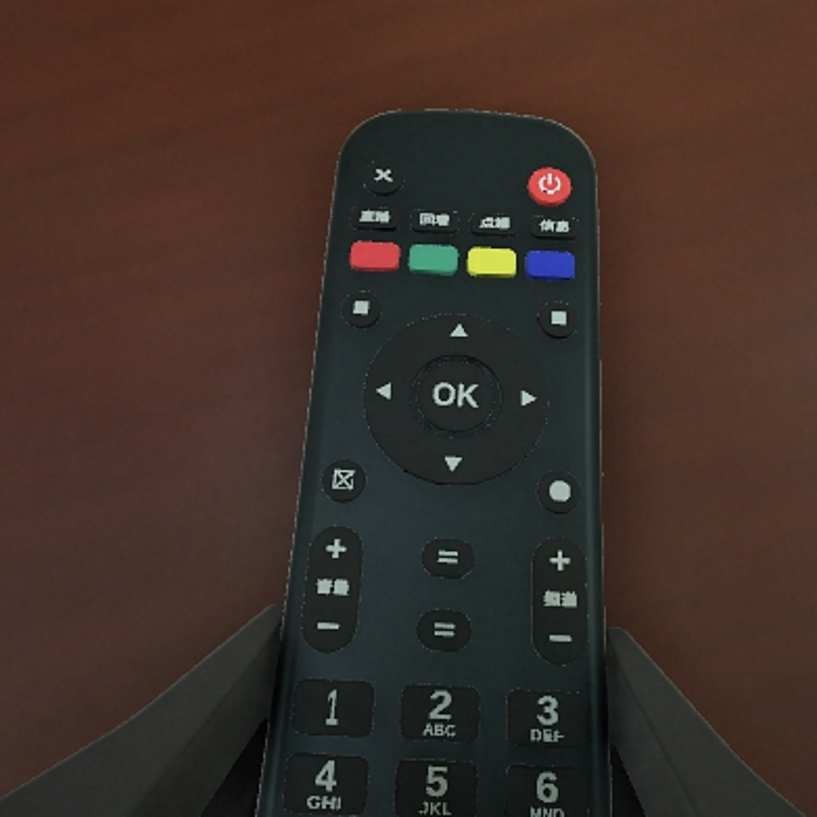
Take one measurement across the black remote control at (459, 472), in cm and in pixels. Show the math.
Real size ≈ 4.1 cm
Endpoints: (301, 472), (601, 472)
Apparent size = 601 - 301 = 300 px
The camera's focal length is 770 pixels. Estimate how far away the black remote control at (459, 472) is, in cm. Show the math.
Distance from the camera = focal length × real size / apparent size = 770 × 4.1 / 300 = 10.5 cm
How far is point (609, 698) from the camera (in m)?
0.097
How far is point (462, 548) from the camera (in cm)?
10.0
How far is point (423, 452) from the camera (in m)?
0.104
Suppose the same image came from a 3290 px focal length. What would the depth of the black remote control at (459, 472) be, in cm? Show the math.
Distance from the camera = focal length × real size / apparent size = 3290 × 4.1 / 300 = 45.0 cm
